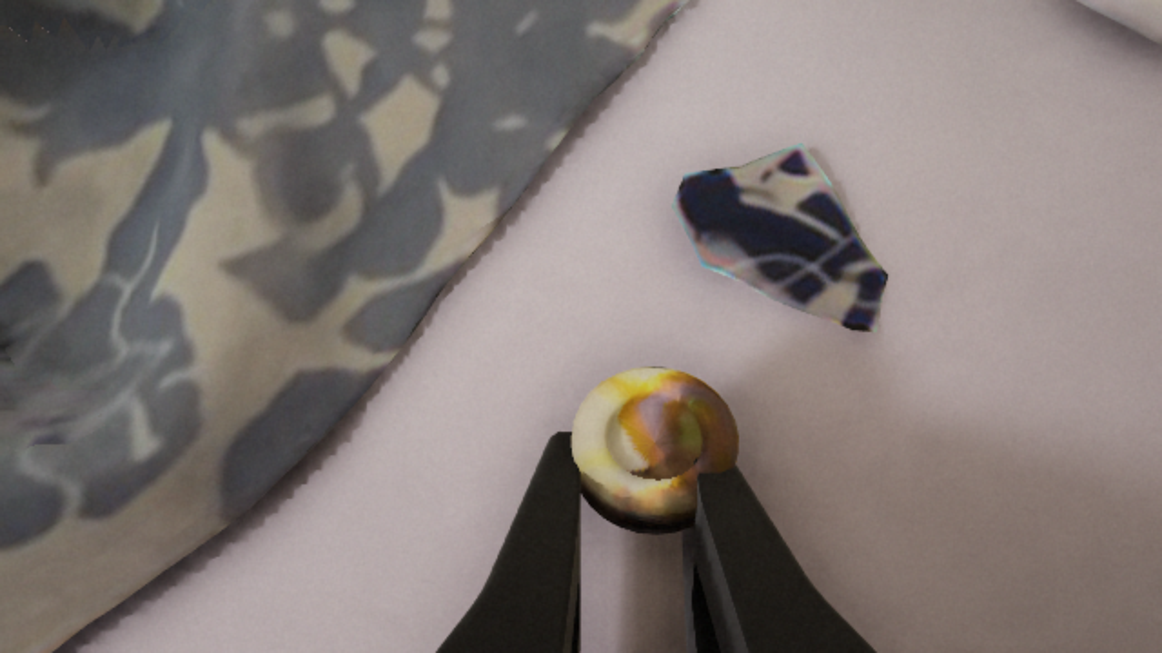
Q: how wide would u say the small round trinket at x=643, y=414 is
A: 1.5 centimeters
Q: Which has the larger depth value, the small round trinket at x=643, y=414 or the small blue fabric scrap?
Options: the small round trinket | the small blue fabric scrap
A: the small blue fabric scrap
